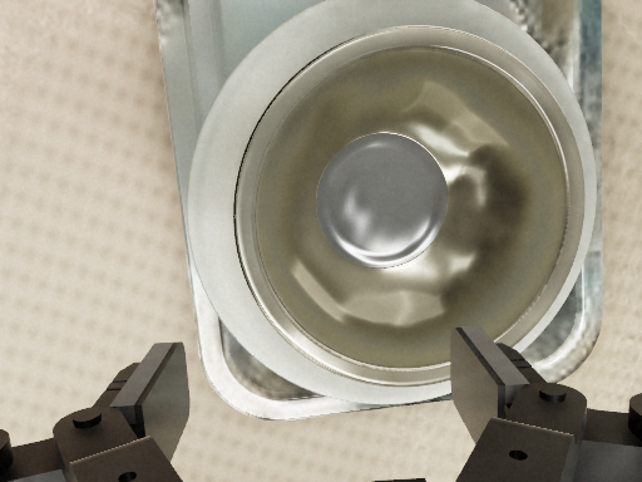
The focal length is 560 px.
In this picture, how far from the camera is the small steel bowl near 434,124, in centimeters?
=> It's about 25.4 cm away.
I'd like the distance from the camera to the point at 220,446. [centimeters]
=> About 27.9 cm from the camera.
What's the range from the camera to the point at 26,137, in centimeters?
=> About 24.2 cm from the camera.
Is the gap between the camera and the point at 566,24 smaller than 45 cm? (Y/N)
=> Y
